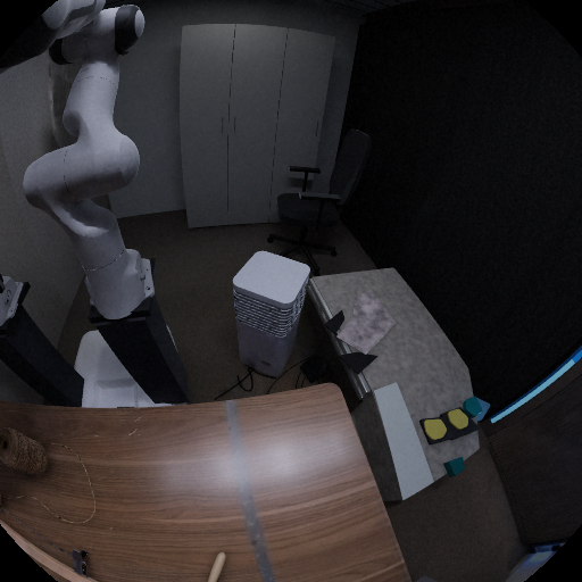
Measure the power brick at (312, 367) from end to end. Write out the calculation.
Physical span ~ 13.2 cm
Endpoints: (306, 359), (320, 377)
Span in pixels = sqrt((320 - 306)**2 + (377 - 359)**2) = 23 px
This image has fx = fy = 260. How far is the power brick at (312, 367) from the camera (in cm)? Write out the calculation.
Distance = focal length * physical span / span in pixels = 260 * 13.2 / 23 = 149.2 cm
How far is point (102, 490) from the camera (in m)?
0.258
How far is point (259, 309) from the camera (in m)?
1.028
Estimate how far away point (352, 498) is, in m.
0.320
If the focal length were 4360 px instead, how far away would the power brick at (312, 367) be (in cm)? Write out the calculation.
Distance = focal length * physical span / span in pixels = 4360 * 13.2 / 23 = 2502.3 cm
